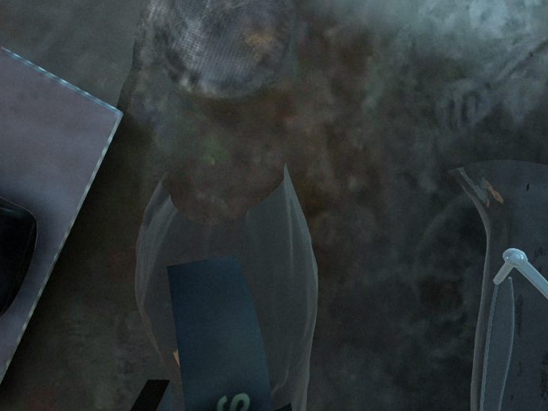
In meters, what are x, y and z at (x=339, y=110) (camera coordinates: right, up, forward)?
(0.029, 0.043, 0.200)

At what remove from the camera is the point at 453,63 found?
20.0 centimetres

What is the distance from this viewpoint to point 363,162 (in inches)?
7.93

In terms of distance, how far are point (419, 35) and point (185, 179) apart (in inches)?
4.83

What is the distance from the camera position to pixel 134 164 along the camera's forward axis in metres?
0.199

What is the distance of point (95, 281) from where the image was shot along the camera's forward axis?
0.663 feet

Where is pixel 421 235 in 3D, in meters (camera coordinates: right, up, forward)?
(0.067, -0.014, 0.204)

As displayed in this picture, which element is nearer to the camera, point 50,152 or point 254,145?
point 50,152

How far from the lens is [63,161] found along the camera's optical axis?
0.169 m

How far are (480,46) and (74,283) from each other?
0.212 m

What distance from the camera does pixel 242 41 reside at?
0.647 ft

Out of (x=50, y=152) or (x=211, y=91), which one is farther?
(x=211, y=91)

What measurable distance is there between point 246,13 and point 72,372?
18.2 centimetres

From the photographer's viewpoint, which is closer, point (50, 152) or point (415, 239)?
point (50, 152)

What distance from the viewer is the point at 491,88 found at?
0.201 metres

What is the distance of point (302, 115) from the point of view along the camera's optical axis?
0.200 meters

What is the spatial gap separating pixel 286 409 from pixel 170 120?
0.439 feet
